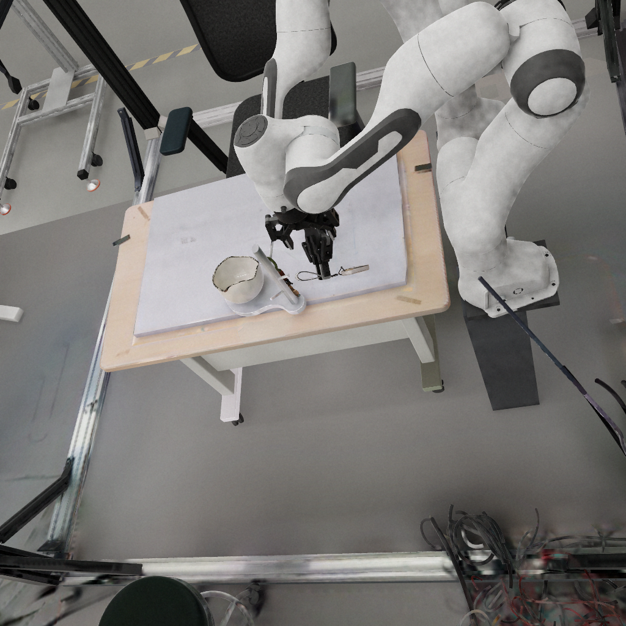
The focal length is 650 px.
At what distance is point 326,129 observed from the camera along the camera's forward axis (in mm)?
1116

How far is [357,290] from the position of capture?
166.1cm

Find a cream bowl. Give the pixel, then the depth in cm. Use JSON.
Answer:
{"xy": [234, 279], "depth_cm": 177.7}

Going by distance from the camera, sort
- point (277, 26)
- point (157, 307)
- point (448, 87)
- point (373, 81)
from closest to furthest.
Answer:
1. point (448, 87)
2. point (277, 26)
3. point (157, 307)
4. point (373, 81)

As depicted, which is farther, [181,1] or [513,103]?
[181,1]

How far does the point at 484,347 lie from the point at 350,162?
806mm

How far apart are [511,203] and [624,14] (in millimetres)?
1977

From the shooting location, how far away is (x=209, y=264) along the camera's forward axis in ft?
6.163

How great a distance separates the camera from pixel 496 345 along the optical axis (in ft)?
5.442

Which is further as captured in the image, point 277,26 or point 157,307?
point 157,307

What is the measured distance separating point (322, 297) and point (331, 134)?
0.628 metres

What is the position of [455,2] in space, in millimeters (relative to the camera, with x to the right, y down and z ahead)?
(321, -702, 1474)

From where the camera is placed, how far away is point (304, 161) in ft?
3.524

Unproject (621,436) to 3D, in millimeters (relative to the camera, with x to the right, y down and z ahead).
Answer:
(571, 228, 1208)

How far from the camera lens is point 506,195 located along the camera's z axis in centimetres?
116.3

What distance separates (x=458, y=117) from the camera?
1627 mm

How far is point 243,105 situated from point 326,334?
103.6 centimetres

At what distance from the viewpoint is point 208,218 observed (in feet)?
6.471
